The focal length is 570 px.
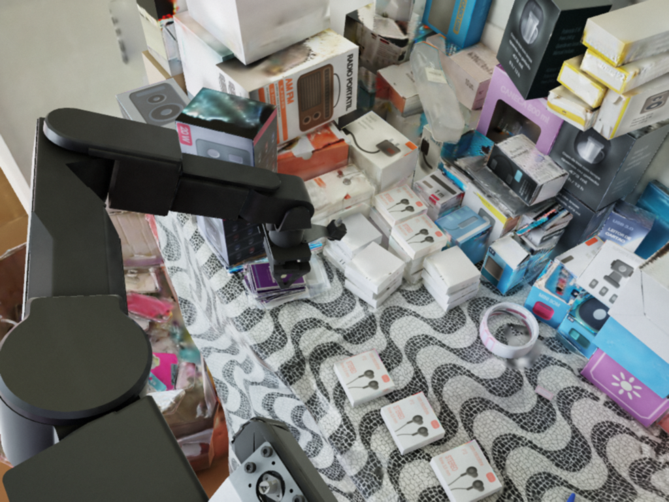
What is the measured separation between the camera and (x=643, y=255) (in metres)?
1.075

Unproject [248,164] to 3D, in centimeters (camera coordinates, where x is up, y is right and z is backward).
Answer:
(13.3, -13.2, -88.3)

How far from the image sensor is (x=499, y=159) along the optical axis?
1052mm

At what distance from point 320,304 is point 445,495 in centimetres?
38.8

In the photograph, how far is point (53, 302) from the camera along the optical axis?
0.505m

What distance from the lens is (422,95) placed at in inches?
44.91

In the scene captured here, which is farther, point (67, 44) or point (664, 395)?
point (67, 44)

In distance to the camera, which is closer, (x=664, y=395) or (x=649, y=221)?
(x=664, y=395)

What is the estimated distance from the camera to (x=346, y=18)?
4.050 ft

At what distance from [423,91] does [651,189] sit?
45.4cm

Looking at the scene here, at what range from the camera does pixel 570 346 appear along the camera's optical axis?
1023 mm

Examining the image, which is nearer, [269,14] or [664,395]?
[664,395]

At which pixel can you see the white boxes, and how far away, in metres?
(456,268), 1.029 metres

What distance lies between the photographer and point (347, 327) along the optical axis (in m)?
1.028

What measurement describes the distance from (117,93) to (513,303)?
125.4 cm

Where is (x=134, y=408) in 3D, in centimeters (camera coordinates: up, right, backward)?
(-12.0, -15.3, -43.7)

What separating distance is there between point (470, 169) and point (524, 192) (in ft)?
0.375

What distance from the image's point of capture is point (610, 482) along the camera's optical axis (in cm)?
86.7
